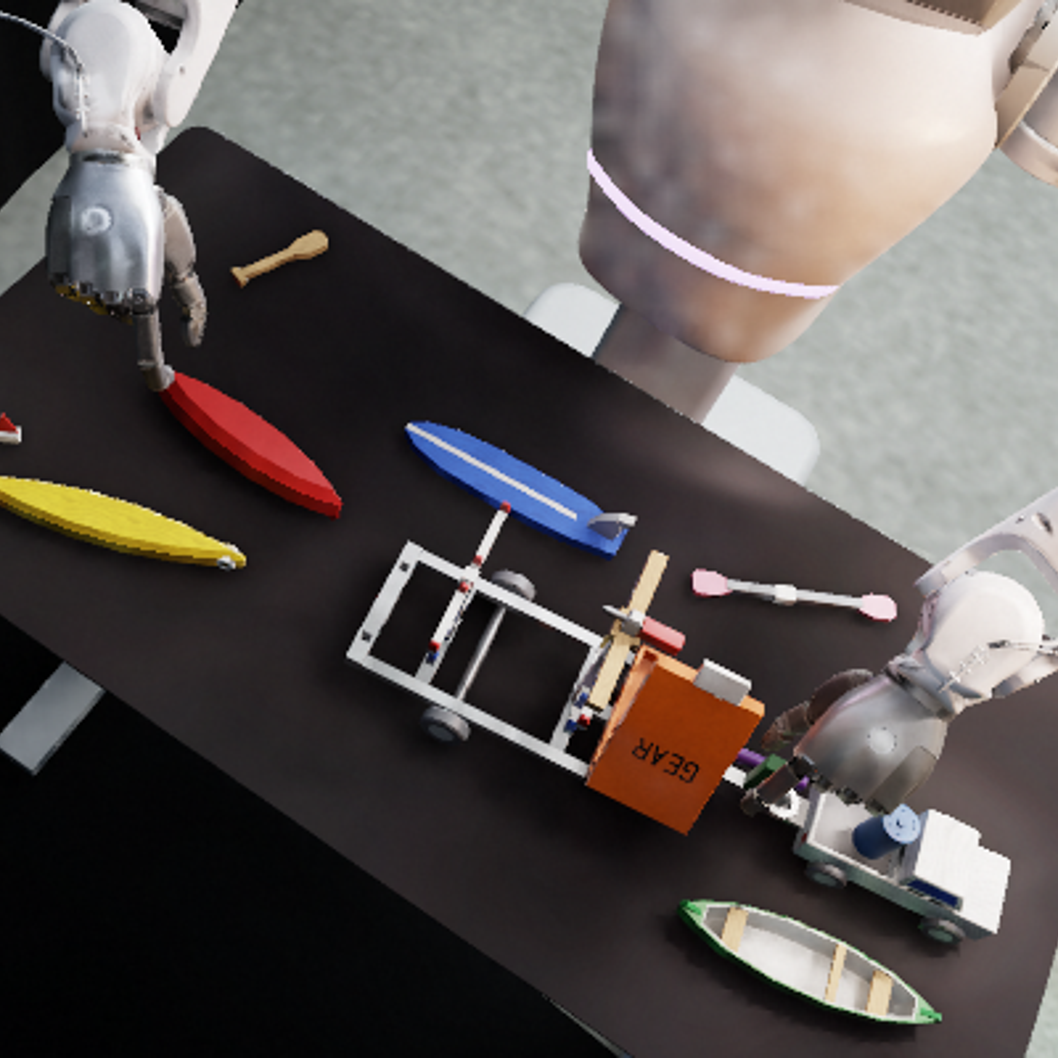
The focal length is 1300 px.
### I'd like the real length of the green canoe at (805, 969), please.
23.5 cm

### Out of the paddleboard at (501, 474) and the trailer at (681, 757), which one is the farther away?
the paddleboard

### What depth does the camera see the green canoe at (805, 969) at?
111.7 cm

